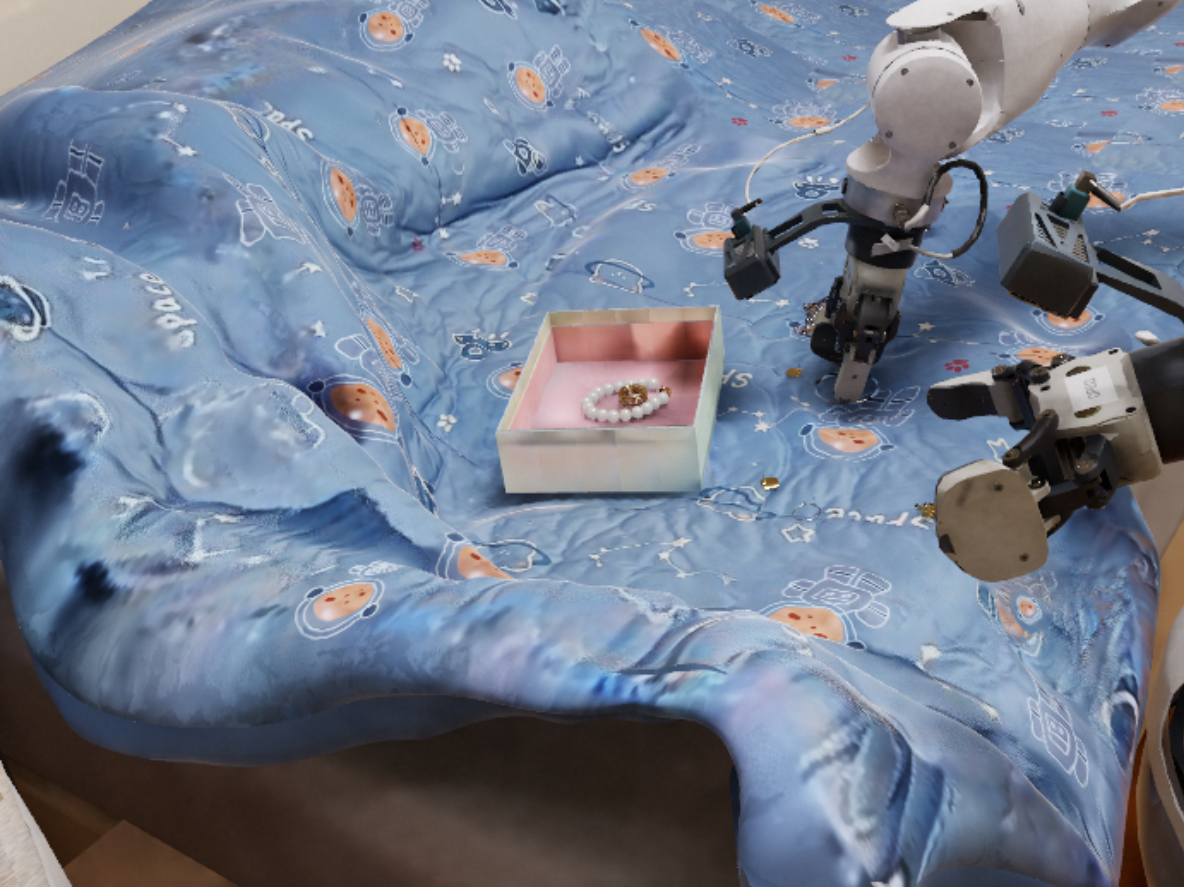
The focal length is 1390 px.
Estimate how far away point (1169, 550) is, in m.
1.486
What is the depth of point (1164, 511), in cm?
132.2
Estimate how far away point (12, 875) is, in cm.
68.6
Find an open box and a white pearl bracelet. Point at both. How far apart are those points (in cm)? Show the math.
Open box: pixel (605, 339), depth ≈ 120.7 cm
White pearl bracelet: pixel (595, 398), depth ≈ 114.7 cm
Gap across the image ≈ 5.1 cm
Depth gap = 120.7 - 114.7 = 6.0 cm
Total distance = sqrt(gap across the image^2 + depth gap^2) = sqrt(5.1^2 + 6.0^2) = 7.9 cm
